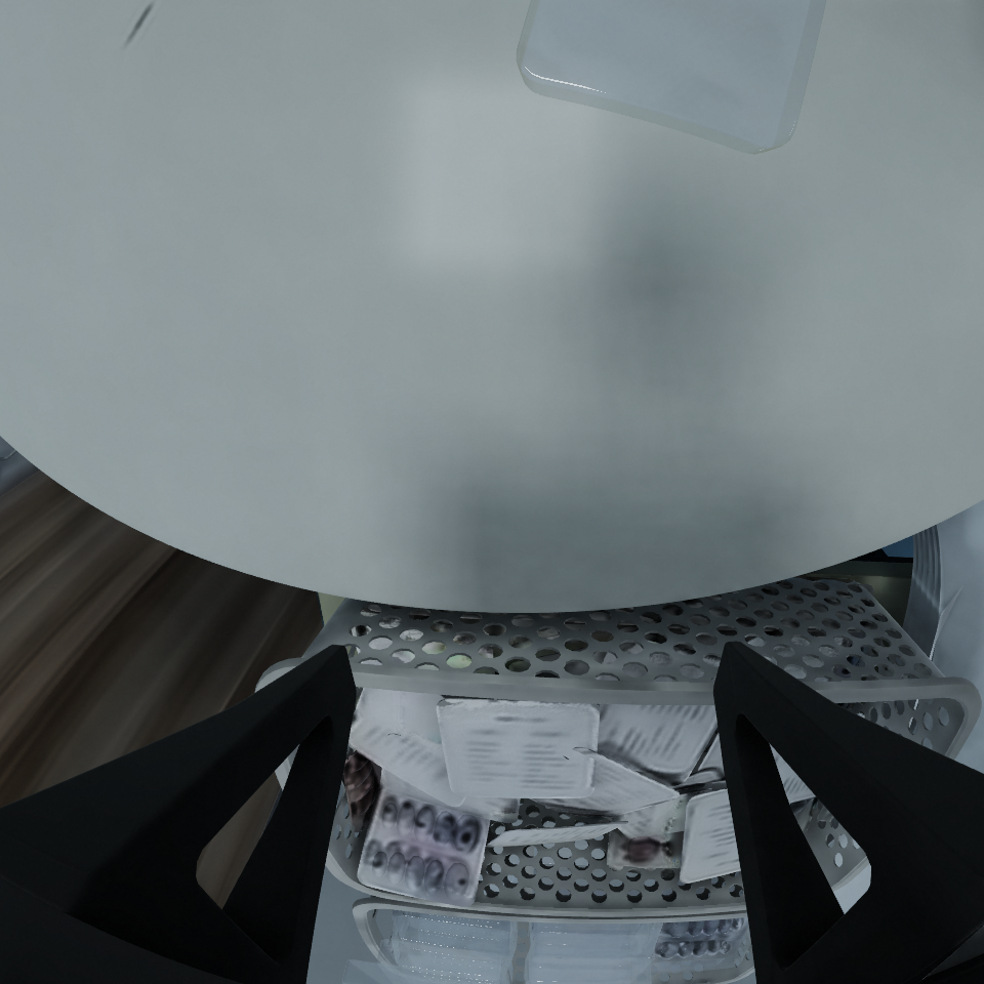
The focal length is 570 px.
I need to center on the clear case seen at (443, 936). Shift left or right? For the clear case seen at (443, 936), it's left.
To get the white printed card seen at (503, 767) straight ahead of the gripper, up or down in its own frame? For pointing at the white printed card seen at (503, 767), the required vertical shift in the tool frame is down.
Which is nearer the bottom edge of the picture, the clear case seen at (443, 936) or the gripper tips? The clear case seen at (443, 936) is nearer the bottom of the picture than the gripper tips.
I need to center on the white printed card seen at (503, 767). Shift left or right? For the white printed card seen at (503, 767), it's left.
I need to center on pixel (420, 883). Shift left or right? For pixel (420, 883), it's left.
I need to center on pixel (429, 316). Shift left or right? For pixel (429, 316), it's left.
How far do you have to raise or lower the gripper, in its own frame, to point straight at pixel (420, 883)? The up/down offset of pixel (420, 883) from the tool axis, in the end effector's frame, is 0.219 metres down.
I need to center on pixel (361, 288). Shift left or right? For pixel (361, 288), it's left.
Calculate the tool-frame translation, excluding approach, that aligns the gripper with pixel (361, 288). The in-plane displacement from the gripper axis to pixel (361, 288) amounts to 0.051 metres left and 0.067 metres up.
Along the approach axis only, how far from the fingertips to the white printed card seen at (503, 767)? 0.070 metres more.
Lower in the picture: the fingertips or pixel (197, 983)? In the picture, pixel (197, 983) appears lower than the fingertips.
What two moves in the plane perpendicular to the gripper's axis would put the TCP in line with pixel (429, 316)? The alignment correction needed for pixel (429, 316) in the gripper frame is 0.031 metres left and 0.057 metres up.
